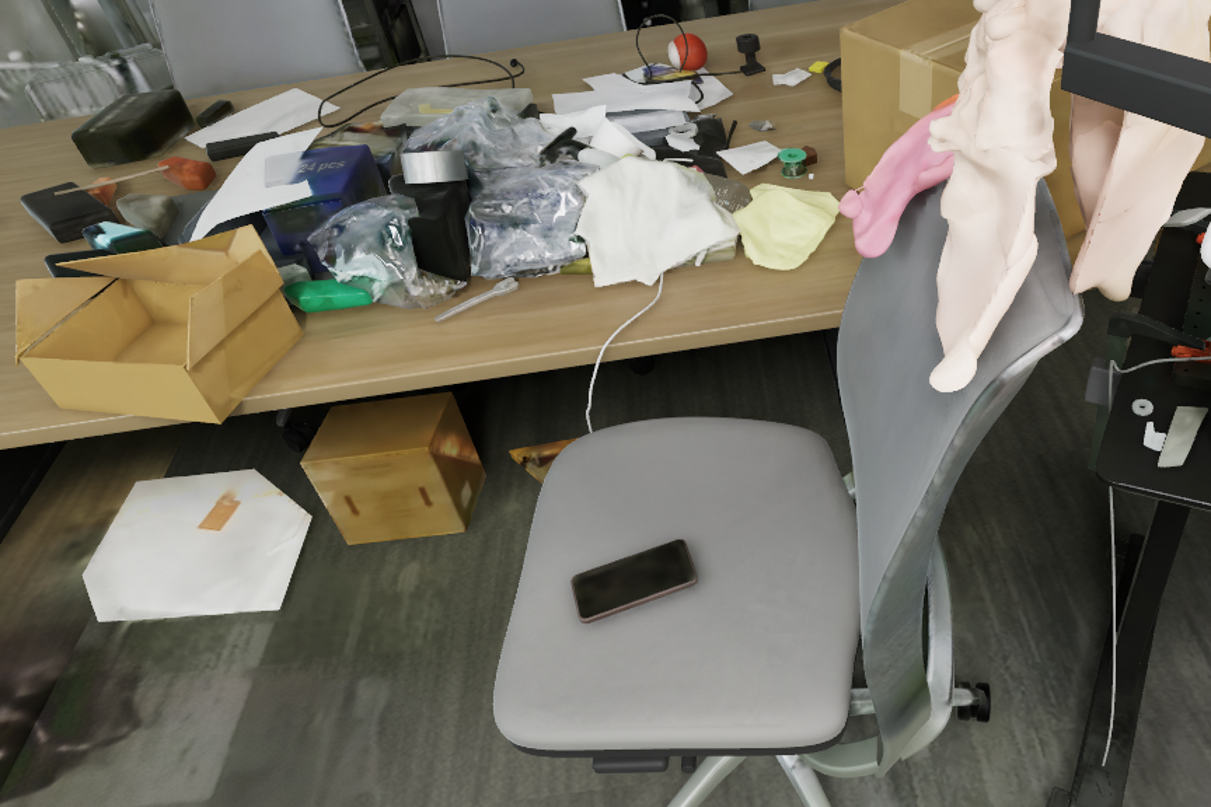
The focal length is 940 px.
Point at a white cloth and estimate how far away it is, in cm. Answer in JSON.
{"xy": [669, 217], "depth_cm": 142.8}
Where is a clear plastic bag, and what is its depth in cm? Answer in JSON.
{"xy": [538, 213], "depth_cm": 145.1}
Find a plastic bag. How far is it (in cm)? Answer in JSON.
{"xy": [360, 254], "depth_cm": 139.6}
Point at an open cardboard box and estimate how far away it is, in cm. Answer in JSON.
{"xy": [210, 336], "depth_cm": 124.9}
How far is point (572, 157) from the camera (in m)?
1.56
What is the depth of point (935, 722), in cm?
106.0
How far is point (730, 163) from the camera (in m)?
1.63
